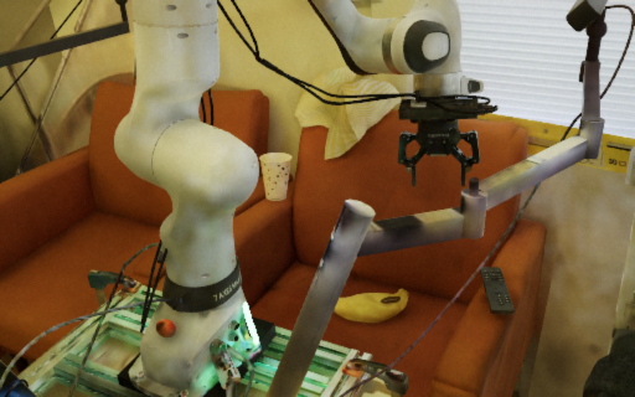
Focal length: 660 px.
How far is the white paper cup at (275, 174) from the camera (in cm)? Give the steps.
Actual span ≈ 13.4 cm
Endpoints: (275, 152), (275, 200)
Span in the image = 200 - 152 = 48 px
Depth = focal length · actual span / span in the image = 660 · 13.4 / 48 = 184.2 cm
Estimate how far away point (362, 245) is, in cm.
69.4
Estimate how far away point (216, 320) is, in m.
1.017
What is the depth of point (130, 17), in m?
1.959
